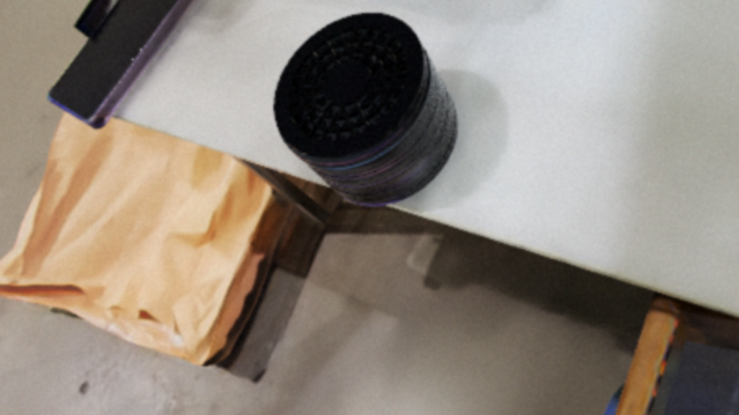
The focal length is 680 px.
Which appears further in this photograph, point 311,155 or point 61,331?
point 61,331

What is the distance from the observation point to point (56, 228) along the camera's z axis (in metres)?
1.07

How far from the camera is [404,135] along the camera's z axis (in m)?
0.38

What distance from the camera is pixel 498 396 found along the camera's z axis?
2.464ft

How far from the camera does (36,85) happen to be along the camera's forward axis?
4.625 ft

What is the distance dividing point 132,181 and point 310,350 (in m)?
0.42

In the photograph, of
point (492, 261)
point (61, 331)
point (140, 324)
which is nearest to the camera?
point (492, 261)

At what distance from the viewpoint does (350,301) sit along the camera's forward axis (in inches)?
34.91

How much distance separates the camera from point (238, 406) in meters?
0.90

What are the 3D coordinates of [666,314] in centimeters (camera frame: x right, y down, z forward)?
(18.0, 6.5, 39.7)

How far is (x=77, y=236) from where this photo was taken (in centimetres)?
107.4

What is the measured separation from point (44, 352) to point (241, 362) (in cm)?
37.5

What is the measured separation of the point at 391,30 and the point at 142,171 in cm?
77.7

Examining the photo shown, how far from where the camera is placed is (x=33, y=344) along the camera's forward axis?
3.652 feet

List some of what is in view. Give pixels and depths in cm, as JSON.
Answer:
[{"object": "black slotted disc", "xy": [345, 93], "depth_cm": 40.2}, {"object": "black smartphone", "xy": [140, 12], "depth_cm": 61.1}]

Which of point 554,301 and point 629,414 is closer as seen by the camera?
point 629,414

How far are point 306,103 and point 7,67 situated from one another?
1.31m

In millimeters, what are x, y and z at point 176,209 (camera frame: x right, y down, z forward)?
(-286, 3, 1037)
